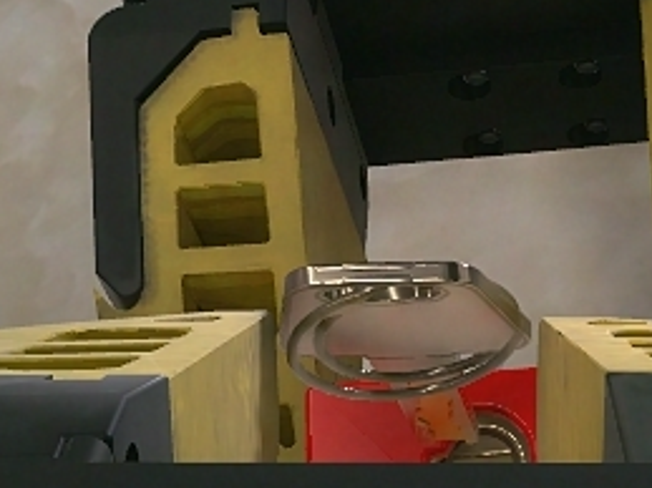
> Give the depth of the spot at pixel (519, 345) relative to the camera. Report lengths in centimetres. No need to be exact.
It's roughly 19 centimetres from the lens.
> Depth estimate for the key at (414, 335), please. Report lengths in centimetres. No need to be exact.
Estimated at 19 centimetres.
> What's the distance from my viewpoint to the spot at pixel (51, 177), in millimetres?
Maybe 518 millimetres.
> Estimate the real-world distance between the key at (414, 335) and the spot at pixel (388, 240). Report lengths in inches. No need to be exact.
I get 10 inches.
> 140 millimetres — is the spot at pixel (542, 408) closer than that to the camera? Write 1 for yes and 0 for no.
0
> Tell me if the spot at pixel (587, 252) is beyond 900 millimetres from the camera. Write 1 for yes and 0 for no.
0
